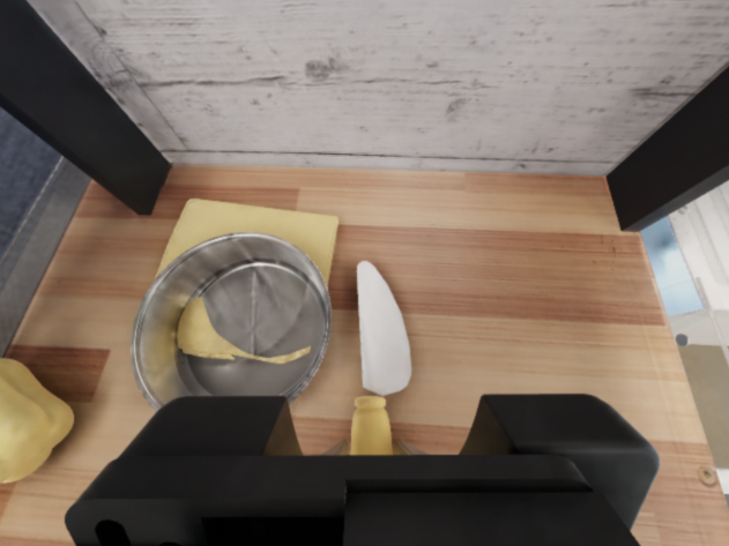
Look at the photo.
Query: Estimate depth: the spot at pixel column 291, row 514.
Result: 3 cm
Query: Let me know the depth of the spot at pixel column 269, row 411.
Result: 4 cm
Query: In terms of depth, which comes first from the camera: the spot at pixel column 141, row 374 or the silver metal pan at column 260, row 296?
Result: The spot at pixel column 141, row 374
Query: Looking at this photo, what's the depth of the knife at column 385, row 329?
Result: 16 cm
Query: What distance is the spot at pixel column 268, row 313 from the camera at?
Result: 18 cm
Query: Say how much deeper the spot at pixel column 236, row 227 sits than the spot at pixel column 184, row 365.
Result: 3 cm
